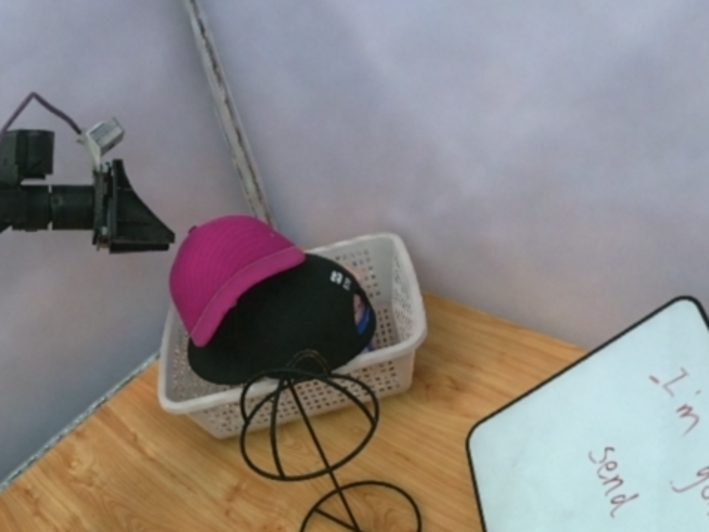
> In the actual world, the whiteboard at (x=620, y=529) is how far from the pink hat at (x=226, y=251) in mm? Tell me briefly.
Estimated: 549 mm.
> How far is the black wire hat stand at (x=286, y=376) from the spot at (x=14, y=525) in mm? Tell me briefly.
Estimated: 563 mm.
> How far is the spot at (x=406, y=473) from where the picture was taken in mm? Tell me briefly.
893 mm, roughly.
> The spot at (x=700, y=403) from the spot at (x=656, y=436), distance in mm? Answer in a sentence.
I'd say 52 mm.
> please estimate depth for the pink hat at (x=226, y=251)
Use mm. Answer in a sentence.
Its depth is about 929 mm.
